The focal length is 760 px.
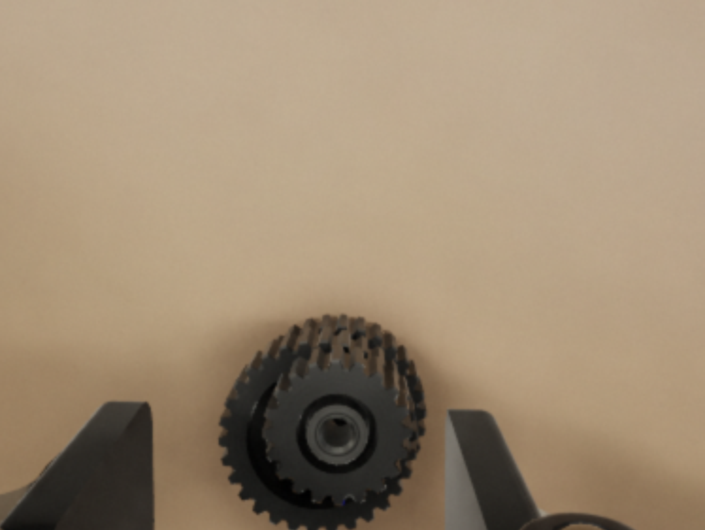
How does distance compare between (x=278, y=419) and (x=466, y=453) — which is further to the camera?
(x=278, y=419)

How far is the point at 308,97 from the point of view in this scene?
139 millimetres

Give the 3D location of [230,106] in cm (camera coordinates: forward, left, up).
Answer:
(14.0, 2.3, 2.9)

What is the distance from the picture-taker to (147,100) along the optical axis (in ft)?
0.458

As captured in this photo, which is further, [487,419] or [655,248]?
[655,248]

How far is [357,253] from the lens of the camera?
143 mm

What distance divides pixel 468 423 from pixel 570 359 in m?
0.055

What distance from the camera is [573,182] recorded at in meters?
0.141

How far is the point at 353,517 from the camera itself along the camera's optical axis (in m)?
0.127

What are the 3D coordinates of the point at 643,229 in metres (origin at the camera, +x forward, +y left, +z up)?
(0.142, -0.054, 0.007)

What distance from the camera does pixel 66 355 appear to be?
14.7 centimetres

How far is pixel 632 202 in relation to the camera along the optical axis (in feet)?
0.463

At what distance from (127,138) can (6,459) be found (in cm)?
6.6

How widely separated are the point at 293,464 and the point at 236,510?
4.1 cm

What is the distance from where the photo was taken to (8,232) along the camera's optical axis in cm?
14.3

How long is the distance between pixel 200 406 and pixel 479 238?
62mm

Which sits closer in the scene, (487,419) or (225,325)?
(487,419)
